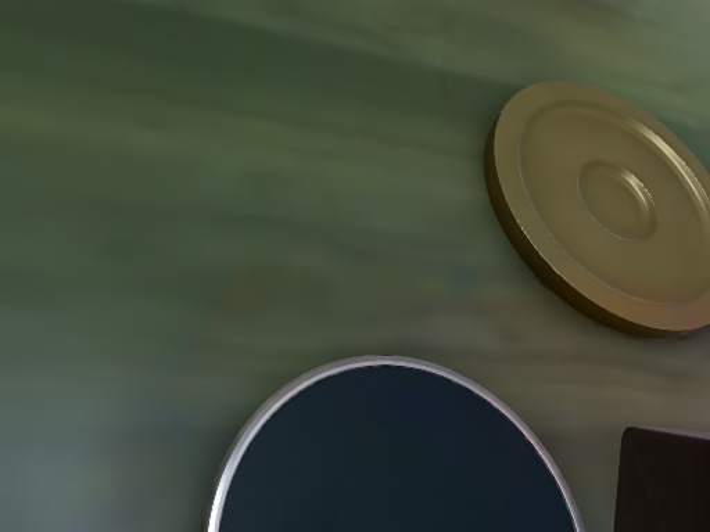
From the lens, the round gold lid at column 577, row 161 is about 27.8 cm away.
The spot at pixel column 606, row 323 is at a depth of 24.7 cm.
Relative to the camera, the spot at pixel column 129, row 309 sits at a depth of 18.8 cm.
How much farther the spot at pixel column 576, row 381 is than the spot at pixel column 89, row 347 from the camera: 5.4 cm.
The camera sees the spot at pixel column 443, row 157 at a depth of 26.0 cm.
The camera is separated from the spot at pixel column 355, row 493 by 18.1 cm.
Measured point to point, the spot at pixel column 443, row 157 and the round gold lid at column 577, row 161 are 5.6 cm apart.
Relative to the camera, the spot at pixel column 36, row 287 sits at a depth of 18.1 cm.
